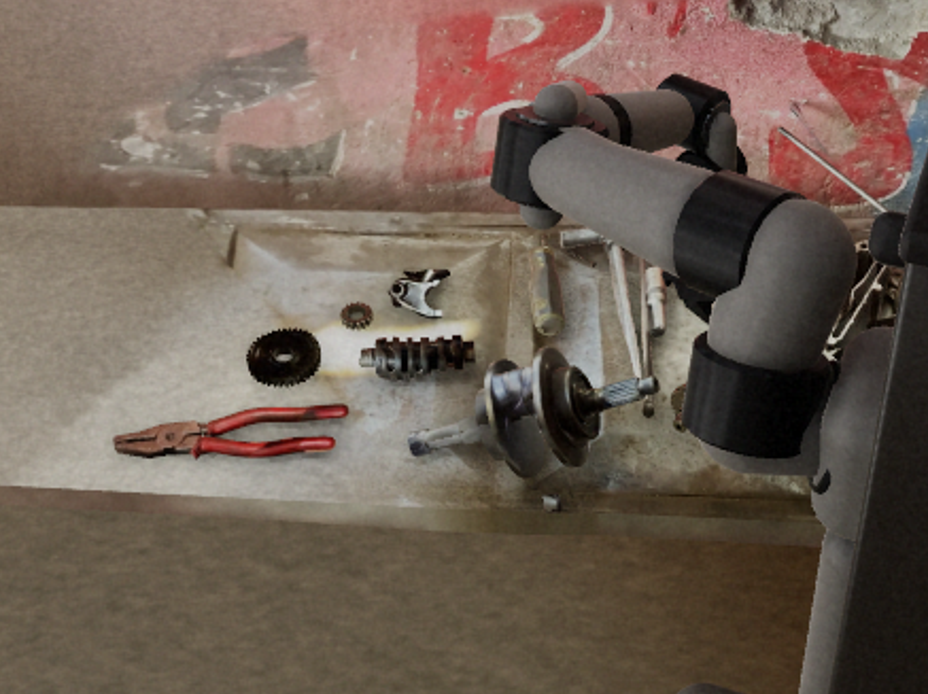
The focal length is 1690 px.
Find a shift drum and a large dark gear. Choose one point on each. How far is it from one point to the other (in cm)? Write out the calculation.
Shift drum: pixel (440, 349), depth ≈ 169.6 cm
Large dark gear: pixel (272, 342), depth ≈ 174.7 cm
Gap across the image ≈ 17.4 cm
Depth gap = 174.7 − 169.6 = 5.1 cm
Distance = √(gap across the image² + depth gap²) = √(17.4² + 5.1²) = 18.1 cm
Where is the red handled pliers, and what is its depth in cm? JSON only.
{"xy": [170, 440], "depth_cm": 166.4}
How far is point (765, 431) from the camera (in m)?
1.144
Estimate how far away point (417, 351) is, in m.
1.698
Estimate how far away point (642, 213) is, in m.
1.196
